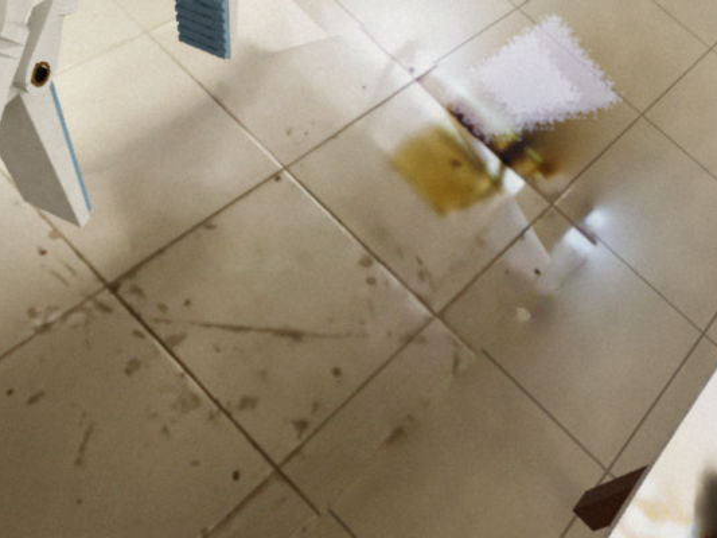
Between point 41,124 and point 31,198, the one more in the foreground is point 41,124.
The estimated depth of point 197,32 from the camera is 0.258 m.
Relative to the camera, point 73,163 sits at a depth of 0.202 m.
